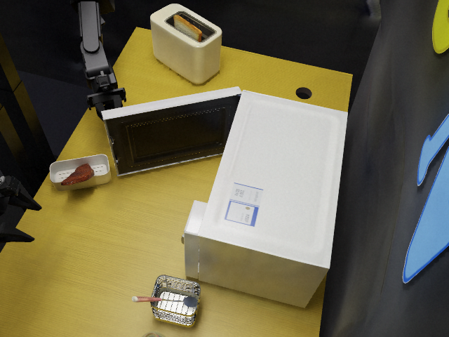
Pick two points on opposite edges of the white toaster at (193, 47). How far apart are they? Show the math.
Real size ≈ 25.9 cm
Opposite edges: (150, 21), (220, 63)
Size in the image = √((220 - 150)² + (63 - 21)²) = 82 px
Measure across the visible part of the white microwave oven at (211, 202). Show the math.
Real size ≈ 47.9 cm
Opposite edges: (194, 277), (239, 87)
Size in the image = √((239 - 194)² + (277 - 87)²) = 195 px
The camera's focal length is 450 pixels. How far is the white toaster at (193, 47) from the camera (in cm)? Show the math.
Depth = focal length × real size / size in the image = 450 × 25.9 / 82 = 142.1 cm
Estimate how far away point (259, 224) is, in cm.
91.8
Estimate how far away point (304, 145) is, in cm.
104.6
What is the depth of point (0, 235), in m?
0.772
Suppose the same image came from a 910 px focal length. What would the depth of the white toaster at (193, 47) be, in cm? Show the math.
Depth = focal length × real size / size in the image = 910 × 25.9 / 82 = 287.4 cm
